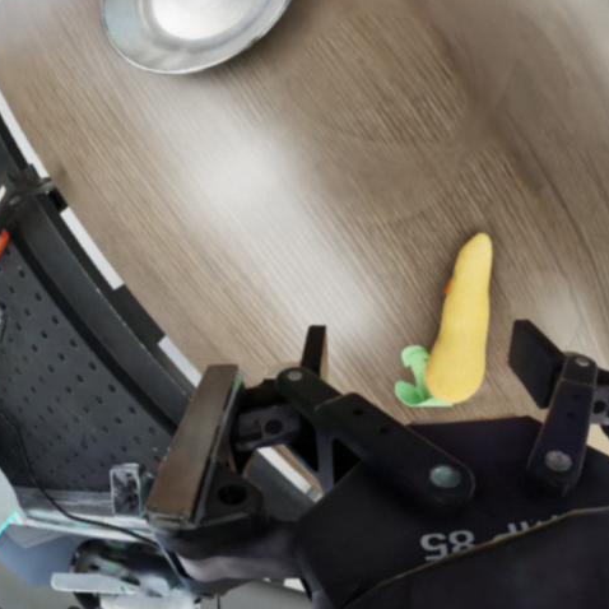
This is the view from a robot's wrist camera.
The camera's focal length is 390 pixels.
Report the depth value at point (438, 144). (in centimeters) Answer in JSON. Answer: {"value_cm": 21.8}
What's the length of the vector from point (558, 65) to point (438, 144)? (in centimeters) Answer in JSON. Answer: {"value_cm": 10.7}
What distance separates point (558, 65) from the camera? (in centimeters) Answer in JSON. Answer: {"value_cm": 18.4}
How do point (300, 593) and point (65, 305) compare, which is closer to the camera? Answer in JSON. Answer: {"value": "point (65, 305)"}
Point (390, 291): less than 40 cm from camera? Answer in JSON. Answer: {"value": true}
